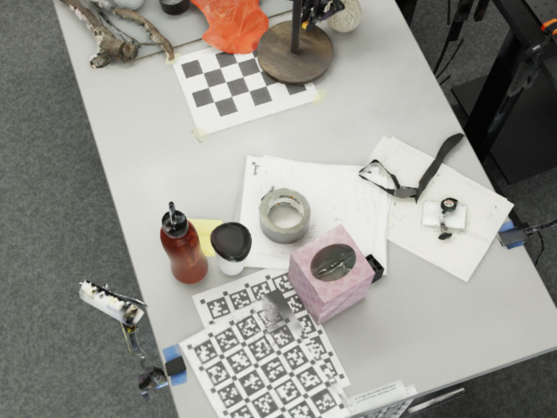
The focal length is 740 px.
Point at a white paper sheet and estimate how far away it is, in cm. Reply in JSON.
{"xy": [404, 228], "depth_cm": 149.3}
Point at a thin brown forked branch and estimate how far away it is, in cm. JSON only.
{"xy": [129, 16], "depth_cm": 168.6}
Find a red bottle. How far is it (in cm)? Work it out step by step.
Location: (179, 250)
Opposite edges: (169, 258), (201, 247)
Size in the image = √((201 − 169)² + (258 − 247)²) = 34 px
True size ≈ 6.2 cm
Depth = focal length × true size ÷ size in the image = 740 × 6.2 ÷ 34 = 134.9 cm
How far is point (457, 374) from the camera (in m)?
1.379
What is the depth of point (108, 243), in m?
2.308
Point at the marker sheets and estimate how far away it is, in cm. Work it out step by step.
Location: (239, 359)
Opposite edges: (205, 393), (324, 330)
Size in the image = √((324 − 205)² + (393 − 330)²) = 135 px
True size ≈ 25.6 cm
Depth = focal length × true size ÷ size in the image = 740 × 25.6 ÷ 135 = 140.3 cm
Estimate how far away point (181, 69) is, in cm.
165.2
